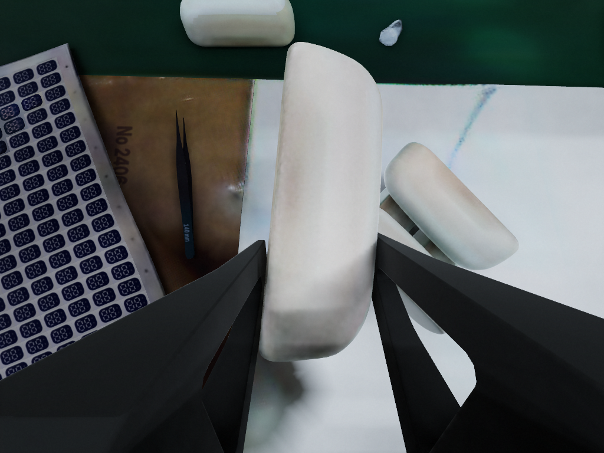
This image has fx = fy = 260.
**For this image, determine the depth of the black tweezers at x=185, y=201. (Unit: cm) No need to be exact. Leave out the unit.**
24

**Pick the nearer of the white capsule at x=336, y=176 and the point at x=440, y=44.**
white capsule at x=336, y=176

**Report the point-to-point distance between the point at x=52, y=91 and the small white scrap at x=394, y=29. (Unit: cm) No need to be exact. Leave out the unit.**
34

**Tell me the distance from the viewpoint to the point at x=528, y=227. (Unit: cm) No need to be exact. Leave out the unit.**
25

